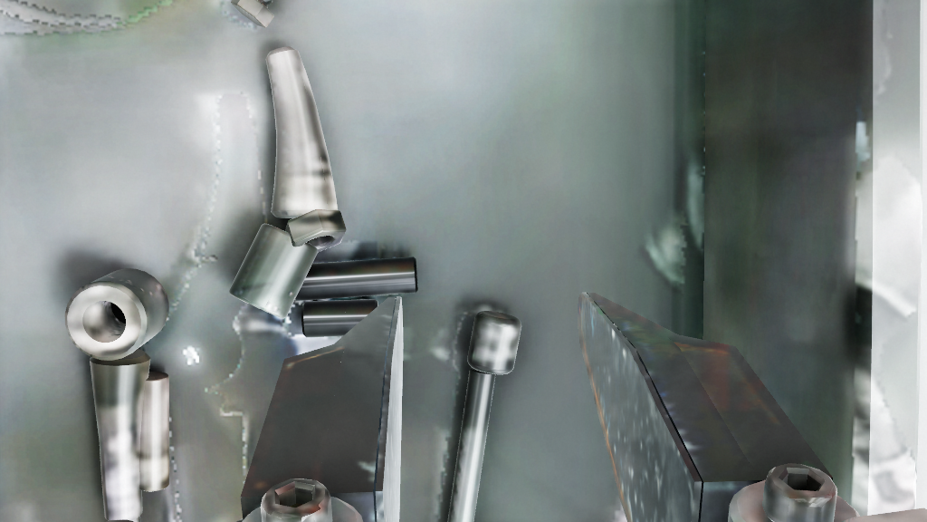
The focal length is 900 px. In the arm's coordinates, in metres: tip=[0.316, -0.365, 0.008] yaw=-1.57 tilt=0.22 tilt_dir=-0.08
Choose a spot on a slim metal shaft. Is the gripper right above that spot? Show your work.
Slim metal shaft: at (367, 282)
Going straight down, the gripper lands at: (458, 242)
Error right in the picture ≈ -0.023 m
Error up in the picture ≈ -0.008 m
Picture right, in the arm's axes = (cos(yaw), sin(yaw)) = (cos(-1.57), sin(-1.57)) = (0.001, -1.000)
Picture up, in the arm's axes = (-sin(yaw), cos(yaw)) = (1.000, 0.001)
Move = error right × picture right + error up × picture up = -0.023 × (0.001, -1.000) + (-0.008) × (1.000, 0.001) = (-0.008, 0.023) m
Target = tip + move = (0.316, -0.365) + (-0.008, 0.023) = (0.308, -0.342) m
Distance to move = √((-0.008)² + 0.023²) = 0.024 m
Lined up (within 0.02 m)? 0.024 ≥ 0.02, so no
